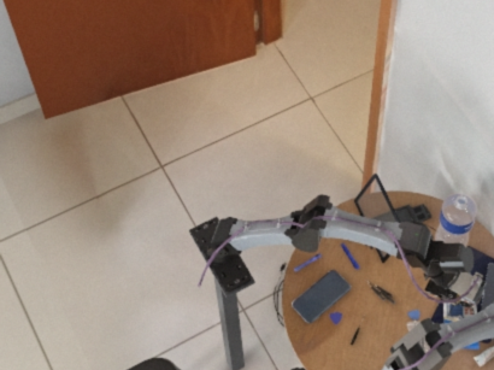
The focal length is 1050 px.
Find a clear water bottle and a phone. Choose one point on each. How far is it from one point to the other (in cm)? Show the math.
Clear water bottle: pixel (452, 213), depth ≈ 253.0 cm
Phone: pixel (336, 283), depth ≈ 262.6 cm
Difference in the image plane ≈ 34.1 cm
Depth difference = 262.6 - 253.0 = 9.6 cm
Distance = sqrt(difference in the image plane^2 + depth difference^2) = sqrt(34.1^2 + 9.6^2) = 35.4 cm
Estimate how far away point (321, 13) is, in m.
4.127
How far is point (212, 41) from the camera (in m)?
3.805
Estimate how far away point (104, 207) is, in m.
3.570
